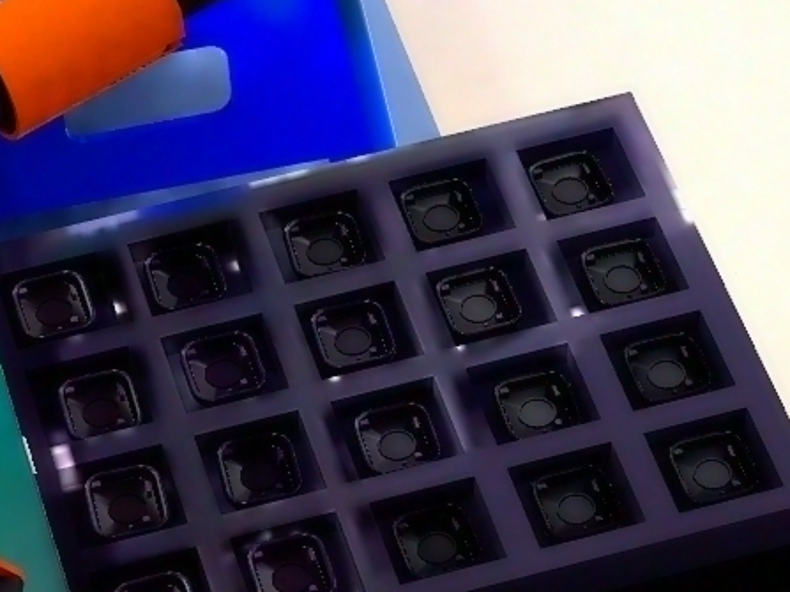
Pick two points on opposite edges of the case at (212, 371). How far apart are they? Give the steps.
Actual size ≈ 4.8 cm
Endpoints: (185, 378), (261, 359)
Size in pixels = √((261 - 185)² + (378 - 359)²) = 78 px
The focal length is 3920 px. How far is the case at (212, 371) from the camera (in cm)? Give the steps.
Distance from the camera = focal length × actual size / size in pixels = 3920 × 4.8 / 78 = 241.2 cm
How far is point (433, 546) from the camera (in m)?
2.286
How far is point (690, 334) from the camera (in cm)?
239.1
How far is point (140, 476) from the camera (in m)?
2.331
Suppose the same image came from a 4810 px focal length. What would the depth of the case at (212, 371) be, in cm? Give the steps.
Distance from the camera = focal length × actual size / size in pixels = 4810 × 4.8 / 78 = 296.0 cm
